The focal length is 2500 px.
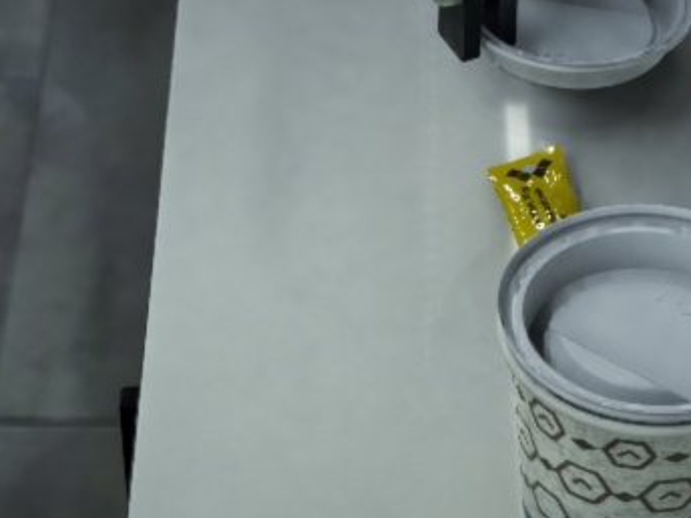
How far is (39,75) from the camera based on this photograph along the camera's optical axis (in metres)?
2.410

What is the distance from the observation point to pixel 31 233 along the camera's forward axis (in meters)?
2.238

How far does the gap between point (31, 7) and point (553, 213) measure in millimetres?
1619

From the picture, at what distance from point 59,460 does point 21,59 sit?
542 mm

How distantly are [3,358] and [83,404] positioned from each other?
9.1cm

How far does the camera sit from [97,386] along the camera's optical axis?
2093 mm

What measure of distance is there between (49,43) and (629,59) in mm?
1605

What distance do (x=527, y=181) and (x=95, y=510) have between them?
3.575 ft

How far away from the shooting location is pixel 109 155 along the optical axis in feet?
7.607

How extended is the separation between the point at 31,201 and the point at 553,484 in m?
1.563

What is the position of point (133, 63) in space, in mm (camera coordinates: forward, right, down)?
(2423, -205, -189)

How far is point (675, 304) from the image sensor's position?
76.3 cm

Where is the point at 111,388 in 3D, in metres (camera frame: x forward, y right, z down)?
(2.091, -0.195, 0.108)

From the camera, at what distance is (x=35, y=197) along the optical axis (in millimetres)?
2275

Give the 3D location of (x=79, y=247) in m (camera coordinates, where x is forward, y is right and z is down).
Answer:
(2.223, -0.236, -0.010)

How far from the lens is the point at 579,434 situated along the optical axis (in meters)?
0.725

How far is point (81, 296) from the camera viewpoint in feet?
7.139

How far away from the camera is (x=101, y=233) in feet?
7.339
